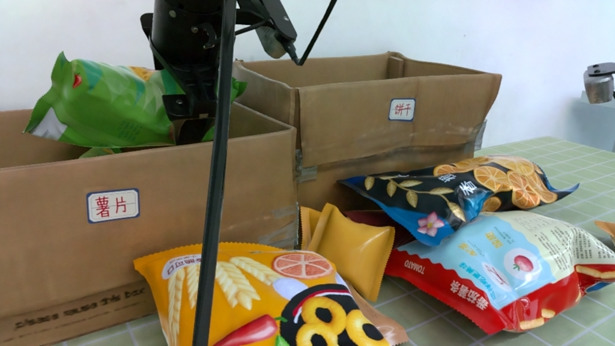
Estimate how far from the lens the small yellow snack packet located at (x=366, y=262) is. Report lengths in inches.

16.8 inches

Pixel (x=167, y=197) and pixel (x=394, y=14): how much farther off is the second one, in inches?

13.2 inches

Tell me the distance from the viewpoint to pixel (x=284, y=26). Report lengths in inches.

15.7 inches

Estimate depth: pixel (x=128, y=68). Report lengths in inches.

17.5 inches

Pixel (x=64, y=46): more than 10 inches from the lens or not?

Yes

How far away does pixel (x=336, y=259) sit from the point where this was shot, in inches?

17.1 inches

Please compute the straight-line distance between the small yellow snack packet located at (x=366, y=262) and pixel (x=394, y=14). Report lengths in inches.

17.0 inches

Is distance camera to pixel (x=323, y=221) smaller than 10 inches?

No

